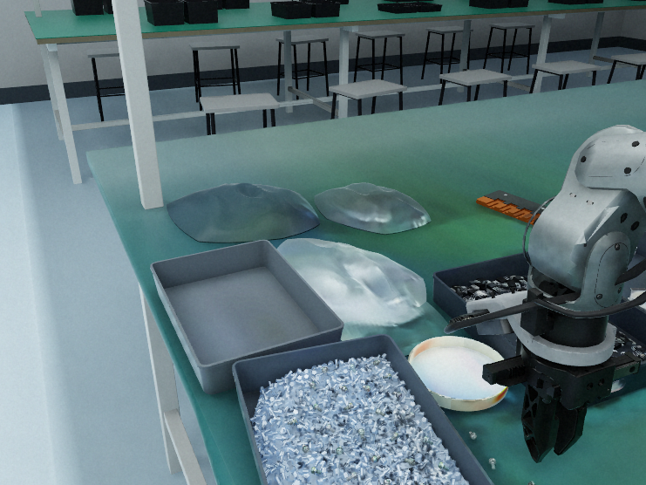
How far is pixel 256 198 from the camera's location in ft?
2.983

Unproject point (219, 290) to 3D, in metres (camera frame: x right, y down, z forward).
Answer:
(-0.126, 0.059, 0.722)

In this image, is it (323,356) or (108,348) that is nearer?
(323,356)

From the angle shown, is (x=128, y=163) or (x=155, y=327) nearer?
(x=128, y=163)

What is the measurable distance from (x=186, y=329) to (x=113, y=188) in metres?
0.466

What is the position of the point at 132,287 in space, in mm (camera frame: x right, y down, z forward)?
(-687, 162, 2150)

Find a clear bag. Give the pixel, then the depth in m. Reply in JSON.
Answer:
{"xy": [377, 207], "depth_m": 0.897}

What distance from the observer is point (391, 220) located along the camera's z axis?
0.884 metres

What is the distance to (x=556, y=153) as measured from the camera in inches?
47.39

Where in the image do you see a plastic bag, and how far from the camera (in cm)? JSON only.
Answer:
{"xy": [264, 211], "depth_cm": 88.1}

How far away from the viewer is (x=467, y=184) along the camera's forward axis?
1046mm

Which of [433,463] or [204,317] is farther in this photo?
[204,317]

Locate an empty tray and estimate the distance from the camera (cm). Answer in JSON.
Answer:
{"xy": [234, 323], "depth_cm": 66.1}

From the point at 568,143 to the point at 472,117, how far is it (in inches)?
10.32

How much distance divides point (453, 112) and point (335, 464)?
46.59 inches

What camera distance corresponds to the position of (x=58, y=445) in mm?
1478

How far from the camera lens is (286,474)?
462mm

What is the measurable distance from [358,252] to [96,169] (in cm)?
59.6

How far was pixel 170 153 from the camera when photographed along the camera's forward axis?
1191 mm

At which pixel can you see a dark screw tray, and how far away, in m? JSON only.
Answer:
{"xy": [251, 372], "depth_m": 0.551}

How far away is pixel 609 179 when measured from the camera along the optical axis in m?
0.361
